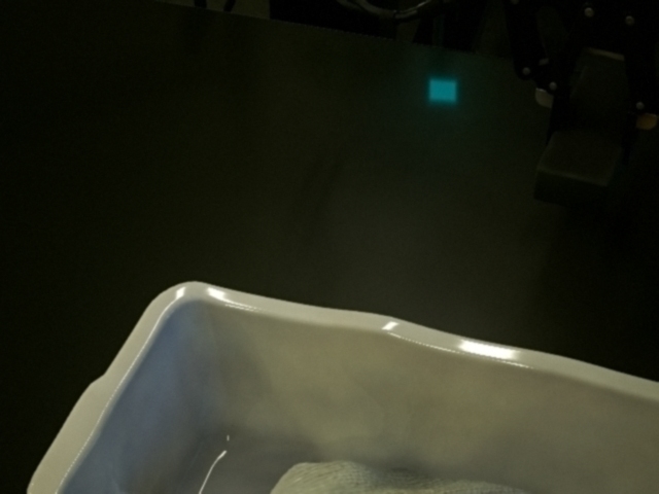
Q1. Checking: how far is the dark grey block at x=570, y=169 from point x=116, y=463?
A1. 357 millimeters

Q2. Based on this photo, what's the distance between point x=287, y=99 and point x=330, y=121?
A2. 42 millimeters

Q3. Work out how far the dark grey block at x=570, y=169 is from the camera's viewpoint.
A3. 1026 millimeters

Q4. From where this photo was taken, how far away is point x=560, y=35?
A4. 2531 millimeters

Q5. Depth reading at point x=472, y=9?
A5. 2280 millimeters

